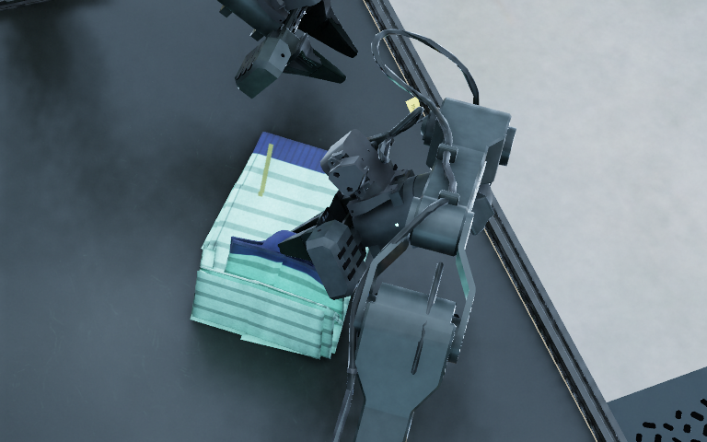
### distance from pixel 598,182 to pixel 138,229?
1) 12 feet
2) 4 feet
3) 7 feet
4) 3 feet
2)

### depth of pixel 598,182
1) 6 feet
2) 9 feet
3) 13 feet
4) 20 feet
2)

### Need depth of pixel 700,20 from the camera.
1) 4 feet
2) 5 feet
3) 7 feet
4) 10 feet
4)

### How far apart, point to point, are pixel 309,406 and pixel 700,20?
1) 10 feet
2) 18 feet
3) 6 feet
3)

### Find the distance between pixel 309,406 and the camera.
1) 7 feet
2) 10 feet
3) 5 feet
3)

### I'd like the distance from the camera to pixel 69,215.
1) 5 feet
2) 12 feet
1)

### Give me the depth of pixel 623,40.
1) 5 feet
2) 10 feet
2)

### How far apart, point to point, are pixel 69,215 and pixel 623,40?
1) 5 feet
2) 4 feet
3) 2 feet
1)

